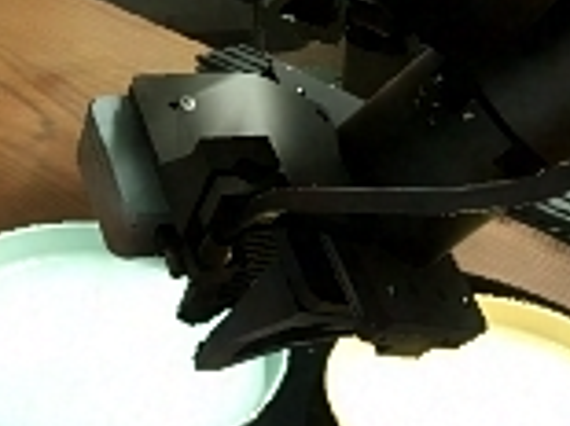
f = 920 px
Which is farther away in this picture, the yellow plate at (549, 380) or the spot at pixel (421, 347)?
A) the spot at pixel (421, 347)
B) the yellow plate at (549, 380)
B)
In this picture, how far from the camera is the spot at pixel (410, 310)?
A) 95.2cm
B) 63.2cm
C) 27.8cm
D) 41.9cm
C)
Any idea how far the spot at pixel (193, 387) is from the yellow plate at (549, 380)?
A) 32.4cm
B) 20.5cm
B)
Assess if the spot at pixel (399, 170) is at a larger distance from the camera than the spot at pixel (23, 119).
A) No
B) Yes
A)
